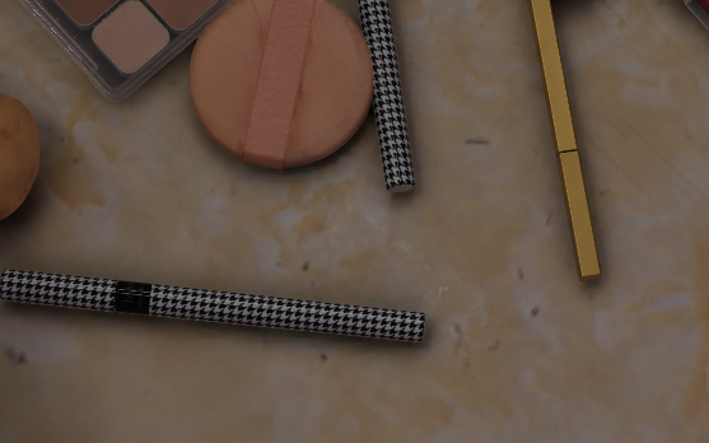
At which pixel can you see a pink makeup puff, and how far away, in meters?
(304, 64), 0.866 meters

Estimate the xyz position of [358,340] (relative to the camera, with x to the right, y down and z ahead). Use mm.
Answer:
(1, 37, 854)

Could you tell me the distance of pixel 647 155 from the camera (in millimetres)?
872

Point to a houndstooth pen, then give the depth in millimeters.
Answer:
[175,304], 845 millimeters

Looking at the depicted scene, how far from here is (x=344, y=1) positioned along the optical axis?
0.881m

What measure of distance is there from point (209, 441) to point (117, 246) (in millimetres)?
67

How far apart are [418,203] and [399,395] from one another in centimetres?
6.1

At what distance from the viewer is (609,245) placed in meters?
0.865

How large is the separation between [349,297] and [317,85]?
2.62 inches

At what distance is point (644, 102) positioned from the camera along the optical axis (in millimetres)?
876

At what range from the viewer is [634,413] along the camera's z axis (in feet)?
2.795

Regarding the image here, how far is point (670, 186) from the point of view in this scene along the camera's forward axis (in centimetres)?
87.0

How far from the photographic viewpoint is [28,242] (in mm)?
858

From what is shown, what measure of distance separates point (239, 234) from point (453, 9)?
3.94 inches

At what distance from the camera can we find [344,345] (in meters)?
0.854

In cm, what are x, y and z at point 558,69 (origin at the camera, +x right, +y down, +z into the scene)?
(6.4, -4.8, 87.0)
